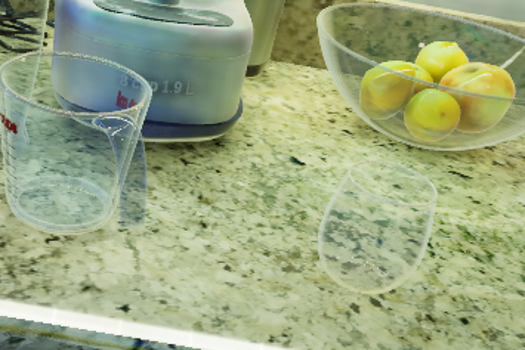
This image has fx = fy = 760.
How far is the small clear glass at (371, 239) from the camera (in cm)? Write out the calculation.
True size ≈ 10.7 cm
Edge pixels: (355, 290), (397, 164)
Size in the image = sqrt((397 - 355)^2 + (290 - 164)^2) = 133 px
Distance = focal length * true size / size in the image = 760 * 10.7 / 133 = 61.1 cm
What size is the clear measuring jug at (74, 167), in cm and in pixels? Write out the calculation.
True size ≈ 15.1 cm
Edge pixels: (74, 53), (74, 234)
Size in the image = 234 - 53 = 181 px
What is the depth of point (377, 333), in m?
0.568
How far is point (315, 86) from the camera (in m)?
0.984
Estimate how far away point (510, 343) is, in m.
0.584
